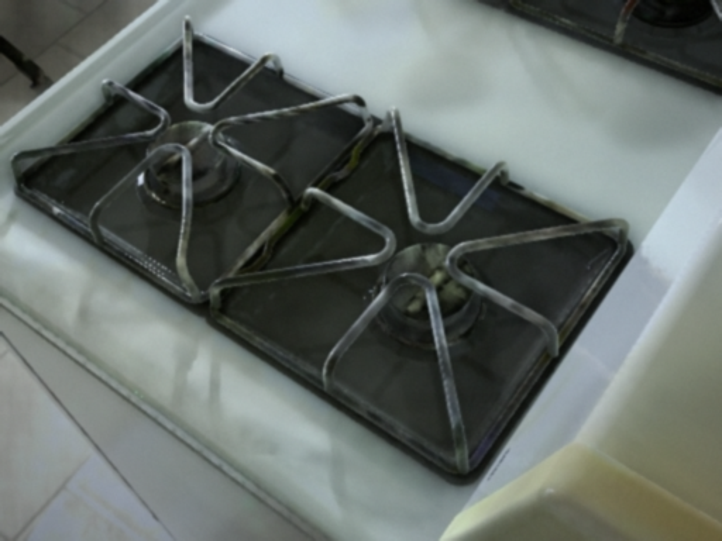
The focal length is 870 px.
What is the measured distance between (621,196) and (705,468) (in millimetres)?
431

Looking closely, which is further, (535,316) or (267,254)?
(267,254)

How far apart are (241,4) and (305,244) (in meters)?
0.286

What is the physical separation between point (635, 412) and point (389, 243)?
0.351 metres

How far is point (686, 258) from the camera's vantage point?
0.299 m

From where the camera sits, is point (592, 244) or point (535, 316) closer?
point (535, 316)

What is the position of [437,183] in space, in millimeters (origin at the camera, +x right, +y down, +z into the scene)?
(61, -69, 694)

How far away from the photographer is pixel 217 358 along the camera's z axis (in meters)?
0.602

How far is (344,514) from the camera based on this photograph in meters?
0.519

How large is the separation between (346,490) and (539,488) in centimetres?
29.1

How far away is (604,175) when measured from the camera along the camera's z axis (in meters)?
0.664

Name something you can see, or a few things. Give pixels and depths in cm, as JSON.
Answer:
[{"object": "grate", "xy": [622, 241], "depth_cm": 61.2}]

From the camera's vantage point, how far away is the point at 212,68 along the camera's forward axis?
0.794 metres

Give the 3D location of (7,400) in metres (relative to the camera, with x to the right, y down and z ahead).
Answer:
(-0.666, 0.246, 1.643)

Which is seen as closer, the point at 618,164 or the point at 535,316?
the point at 535,316

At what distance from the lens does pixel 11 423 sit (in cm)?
161.5

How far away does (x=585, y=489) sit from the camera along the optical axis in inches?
9.64

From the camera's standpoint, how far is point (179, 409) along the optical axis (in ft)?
1.868
